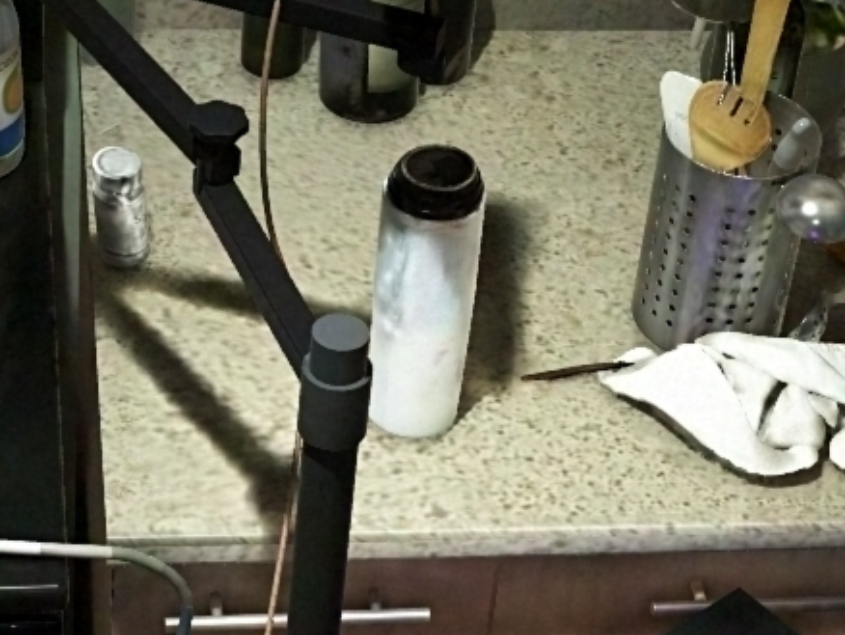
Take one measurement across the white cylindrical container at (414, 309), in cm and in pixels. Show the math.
Real size ≈ 7.2 cm
Endpoints: (372, 305), (472, 316)
Size in pixels = √((472 − 372)² + (316 − 305)²) = 101 px
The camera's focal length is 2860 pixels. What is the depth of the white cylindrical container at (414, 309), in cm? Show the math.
Distance = focal length × real size ÷ size in pixels = 2860 × 7.2 ÷ 101 = 203.9 cm
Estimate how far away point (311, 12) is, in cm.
177.2
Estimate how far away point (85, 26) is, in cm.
177.2
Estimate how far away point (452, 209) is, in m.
1.97
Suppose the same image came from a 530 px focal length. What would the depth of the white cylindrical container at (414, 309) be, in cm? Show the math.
Distance = focal length × real size ÷ size in pixels = 530 × 7.2 ÷ 101 = 37.8 cm
